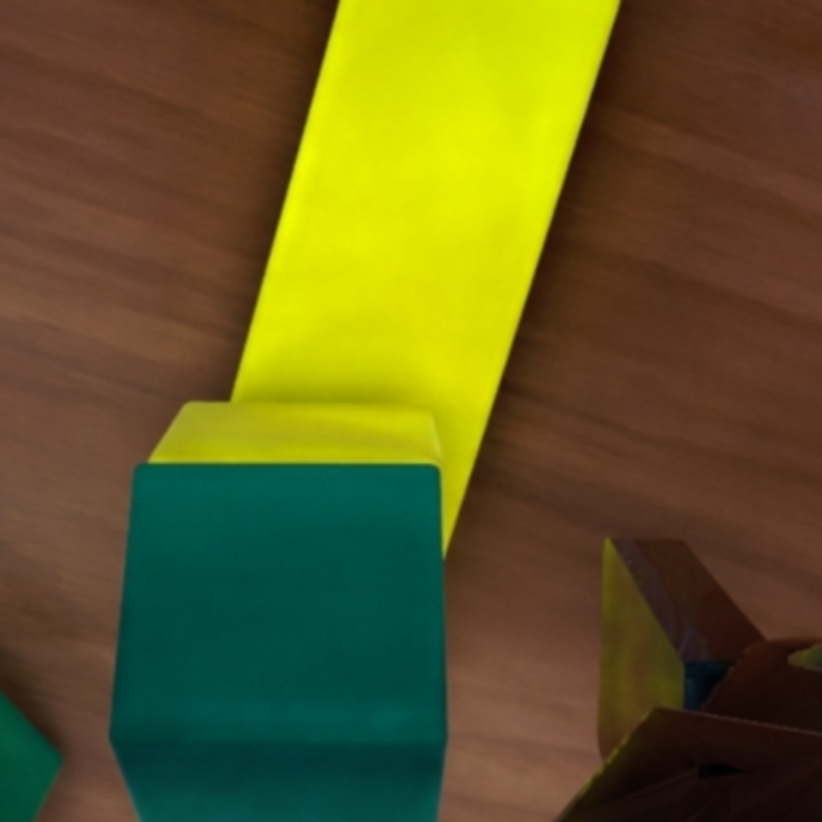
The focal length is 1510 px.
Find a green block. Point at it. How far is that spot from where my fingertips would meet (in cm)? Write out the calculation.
Where the fingertips would meet: pixel (282, 619), depth ≈ 14.9 cm
Green block: pixel (323, 686), depth ≈ 13.1 cm
Ahead = object depth - fingertip depth = 13.1 - 14.9 = -1.8 cm
Right of the fingertips ≈ 0.4 cm
Down from the fingertips ≈ 0.4 cm
Distance = √(ahead² + right² + down²) = √((-1.8)² + 0.4² + 0.4²) = 1.9 cm
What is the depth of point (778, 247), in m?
0.183
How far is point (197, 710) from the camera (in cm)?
13.0
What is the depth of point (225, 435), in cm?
15.3
